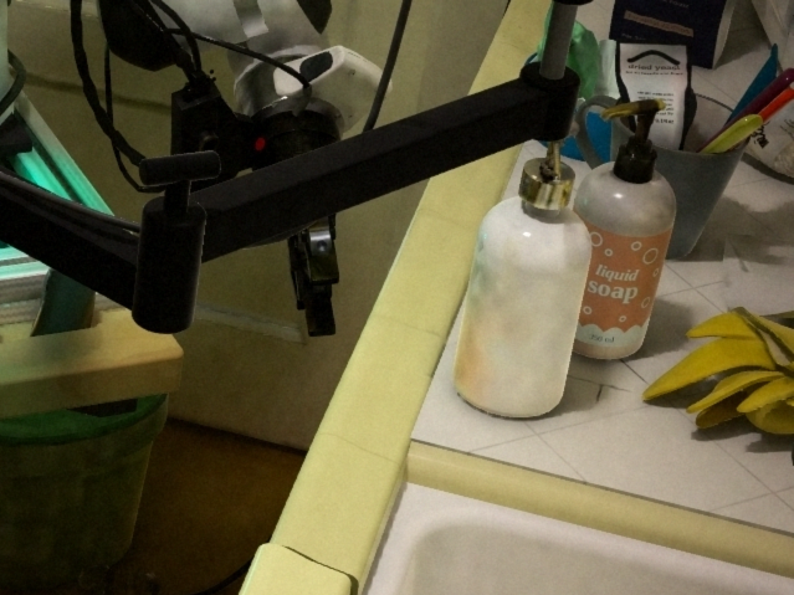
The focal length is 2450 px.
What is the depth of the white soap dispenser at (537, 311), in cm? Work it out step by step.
Physical span ≈ 7.3 cm
Edge pixels: (466, 297), (577, 319)
Apparent span = √((577 − 466)² + (319 − 297)²) = 113 px
Depth = focal length × physical span / apparent span = 2450 × 7.3 / 113 = 158.3 cm
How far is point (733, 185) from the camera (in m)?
1.896
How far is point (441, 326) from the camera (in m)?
1.683
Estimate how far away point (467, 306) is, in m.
1.590
